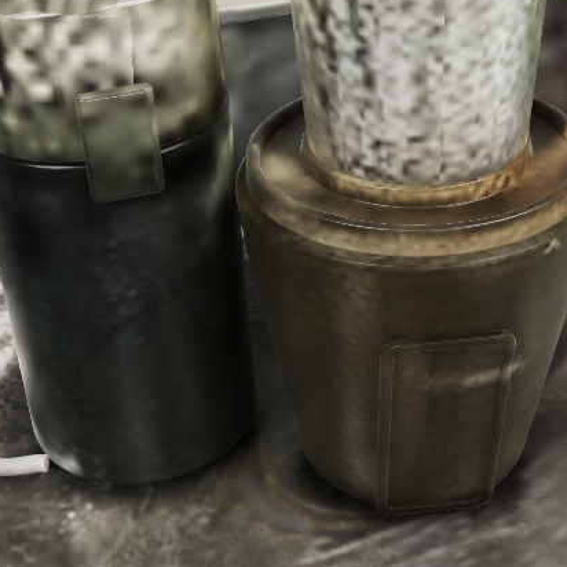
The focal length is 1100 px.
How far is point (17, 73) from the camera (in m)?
0.309
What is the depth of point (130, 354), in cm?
35.9
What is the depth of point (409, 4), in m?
0.279
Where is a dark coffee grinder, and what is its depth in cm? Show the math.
Pixel: (167, 330)
Edges: (8, 314), (246, 281)
Span in the image = √((246 − 8)² + (314 − 281)²) = 240 px
True span ≈ 8.1 cm
Depth = focal length × true span / span in the image = 1100 × 8.1 / 240 = 37.1 cm
